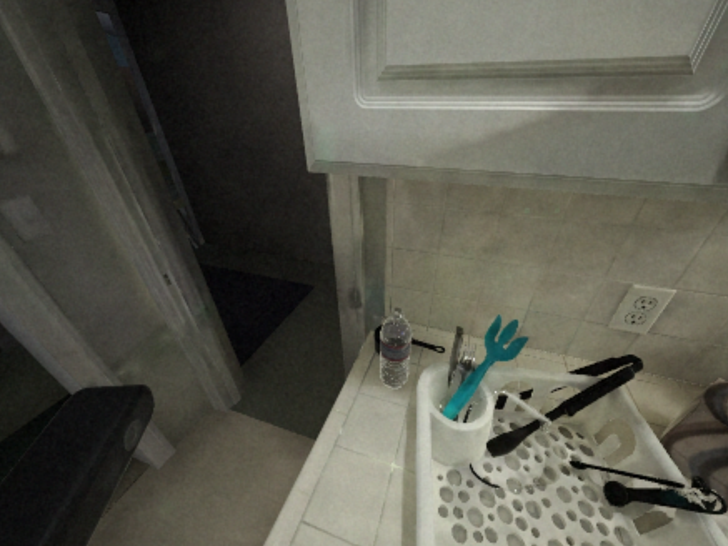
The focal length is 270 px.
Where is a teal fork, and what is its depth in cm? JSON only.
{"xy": [477, 375], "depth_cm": 47.1}
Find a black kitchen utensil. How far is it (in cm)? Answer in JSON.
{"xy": [677, 496], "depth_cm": 33.3}
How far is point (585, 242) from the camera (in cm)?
52.0
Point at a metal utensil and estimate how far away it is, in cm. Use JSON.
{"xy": [457, 352], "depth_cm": 49.4}
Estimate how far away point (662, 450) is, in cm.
37.5
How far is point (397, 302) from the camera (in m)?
0.738
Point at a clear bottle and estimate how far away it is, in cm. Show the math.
Location: (393, 372)
Edge pixels: (379, 347), (411, 347)
Size in the image = 411 - 379 = 32 px
Physical size ≈ 6.0 cm
Distance from the camera = focal length * physical size / size in the image = 270 * 6.0 / 32 = 50.6 cm
